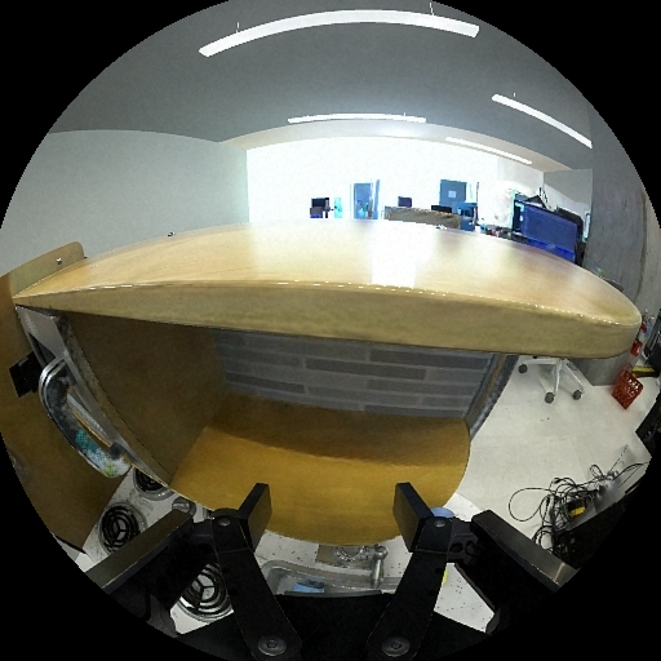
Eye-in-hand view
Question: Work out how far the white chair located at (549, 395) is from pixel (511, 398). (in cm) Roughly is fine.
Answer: Just about 32 cm.

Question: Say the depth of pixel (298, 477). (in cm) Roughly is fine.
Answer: It's roughly 17 cm from the lens.

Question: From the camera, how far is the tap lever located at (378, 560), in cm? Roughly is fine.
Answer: Estimated at 22 cm.

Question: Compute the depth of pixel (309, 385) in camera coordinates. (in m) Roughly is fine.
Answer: Maybe 0.22 m.

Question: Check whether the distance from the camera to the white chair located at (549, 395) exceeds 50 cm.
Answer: Yes.

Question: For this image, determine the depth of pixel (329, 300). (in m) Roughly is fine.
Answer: 0.03 m from the camera.

